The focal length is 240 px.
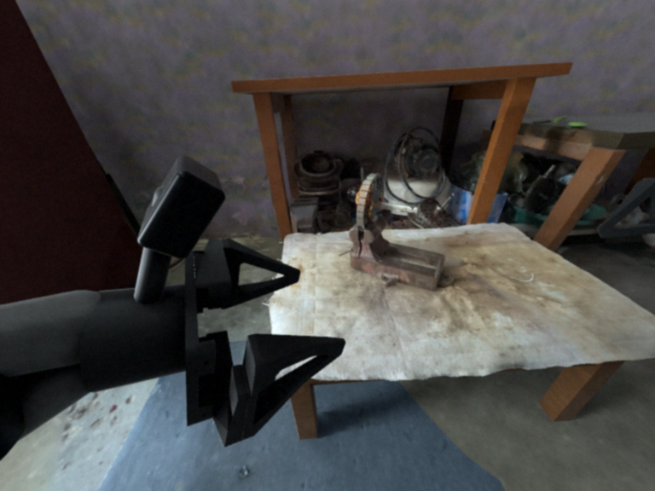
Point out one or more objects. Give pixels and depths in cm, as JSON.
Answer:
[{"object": "stator core", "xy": [364, 213], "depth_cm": 58.0}, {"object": "green basin", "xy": [519, 213], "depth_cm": 113.4}, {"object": "round housing", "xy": [329, 170], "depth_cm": 114.1}]

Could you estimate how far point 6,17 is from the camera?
0.695 meters

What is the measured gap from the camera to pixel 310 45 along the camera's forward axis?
1.089 m

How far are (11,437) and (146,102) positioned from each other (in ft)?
5.076

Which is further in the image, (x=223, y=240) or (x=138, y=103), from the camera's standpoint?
(x=138, y=103)

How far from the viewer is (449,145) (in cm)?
120.8

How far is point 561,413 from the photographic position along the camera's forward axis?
61.6cm

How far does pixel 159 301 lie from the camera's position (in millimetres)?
145

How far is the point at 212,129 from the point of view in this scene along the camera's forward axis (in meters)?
1.267

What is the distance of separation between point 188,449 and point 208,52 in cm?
148.3

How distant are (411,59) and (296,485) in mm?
1564

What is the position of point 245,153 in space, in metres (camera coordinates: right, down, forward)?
(-0.446, -0.497, 1.325)

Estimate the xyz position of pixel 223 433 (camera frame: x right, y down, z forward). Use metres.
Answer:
(-0.059, 0.106, 0.138)

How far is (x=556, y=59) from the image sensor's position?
3.630ft

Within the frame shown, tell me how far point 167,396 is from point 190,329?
33.00 inches

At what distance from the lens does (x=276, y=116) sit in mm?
1232

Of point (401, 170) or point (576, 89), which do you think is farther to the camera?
point (576, 89)

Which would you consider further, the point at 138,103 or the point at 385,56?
the point at 138,103
